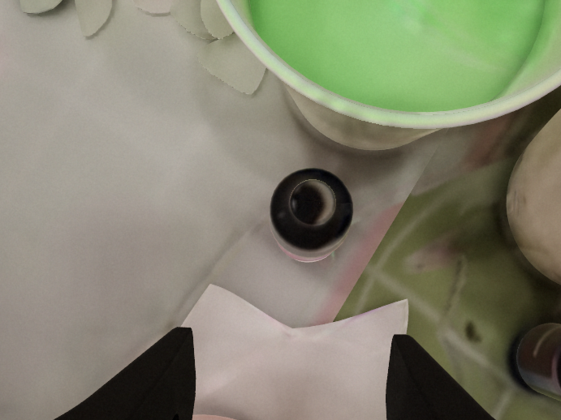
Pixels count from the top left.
| move to the surface at (452,30) in tool frame (meters) | right: 0.033, up: 0.042 and forward: 0.061 |
| move to the surface at (528,186) in tool frame (meters) | right: 0.058, up: 0.002 and forward: 0.066 |
